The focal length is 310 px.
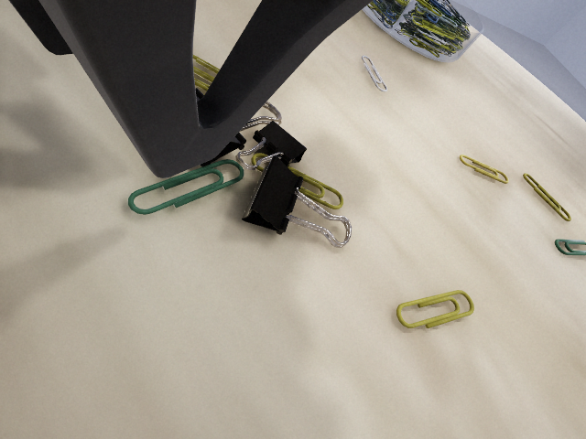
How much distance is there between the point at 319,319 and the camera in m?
0.080

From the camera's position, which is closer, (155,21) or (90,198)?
(155,21)

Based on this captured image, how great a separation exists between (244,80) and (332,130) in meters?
0.080

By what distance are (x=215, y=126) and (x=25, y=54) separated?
0.246ft

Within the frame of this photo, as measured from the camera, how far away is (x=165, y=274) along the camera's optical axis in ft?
0.232

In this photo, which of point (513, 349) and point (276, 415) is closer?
point (276, 415)

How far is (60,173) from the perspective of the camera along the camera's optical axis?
0.073 metres

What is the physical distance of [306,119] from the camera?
12.2 cm

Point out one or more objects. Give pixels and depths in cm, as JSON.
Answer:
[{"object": "black binder clip", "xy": [278, 202], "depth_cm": 8.6}]

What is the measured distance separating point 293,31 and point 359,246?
0.223 ft

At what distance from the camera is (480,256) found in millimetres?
121

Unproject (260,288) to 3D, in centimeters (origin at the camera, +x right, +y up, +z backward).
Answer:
(-0.8, -1.7, -7.8)

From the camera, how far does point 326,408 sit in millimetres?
69

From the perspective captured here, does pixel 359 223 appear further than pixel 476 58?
No

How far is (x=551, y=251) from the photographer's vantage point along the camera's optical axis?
0.473 ft

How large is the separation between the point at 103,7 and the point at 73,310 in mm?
59

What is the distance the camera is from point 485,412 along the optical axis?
85 mm

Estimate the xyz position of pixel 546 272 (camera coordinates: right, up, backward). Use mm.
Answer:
(110, -23, -133)
